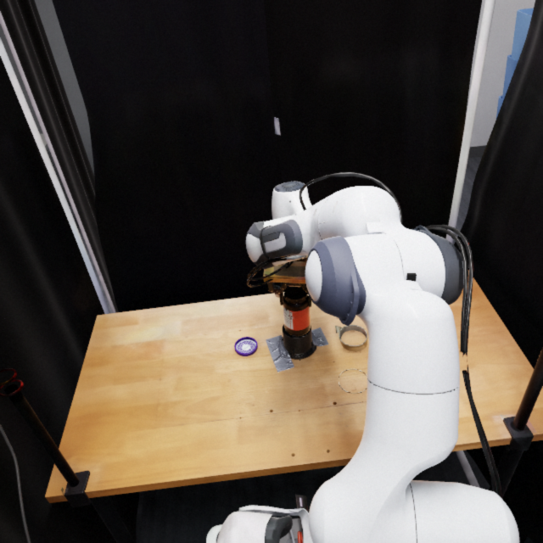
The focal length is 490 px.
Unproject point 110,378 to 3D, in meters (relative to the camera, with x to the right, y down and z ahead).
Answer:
(-0.441, 0.294, 1.333)

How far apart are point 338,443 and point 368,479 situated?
56.7 centimetres

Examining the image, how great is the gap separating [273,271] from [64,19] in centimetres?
77.0

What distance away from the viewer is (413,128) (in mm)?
1537

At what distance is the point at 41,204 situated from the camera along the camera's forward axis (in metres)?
1.303

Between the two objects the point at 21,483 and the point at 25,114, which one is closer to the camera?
the point at 21,483

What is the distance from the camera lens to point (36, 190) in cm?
127.5

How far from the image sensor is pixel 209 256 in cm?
177.0

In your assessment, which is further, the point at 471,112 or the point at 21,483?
the point at 471,112

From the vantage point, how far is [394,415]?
1.845ft

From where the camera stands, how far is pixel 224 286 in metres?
1.861

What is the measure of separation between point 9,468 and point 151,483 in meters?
0.295

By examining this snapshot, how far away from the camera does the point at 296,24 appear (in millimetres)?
1333

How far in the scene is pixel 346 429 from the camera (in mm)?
1153

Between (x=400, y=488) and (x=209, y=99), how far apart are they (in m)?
1.167

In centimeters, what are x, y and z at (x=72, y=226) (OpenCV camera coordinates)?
(-67.0, -15.0, 163.6)
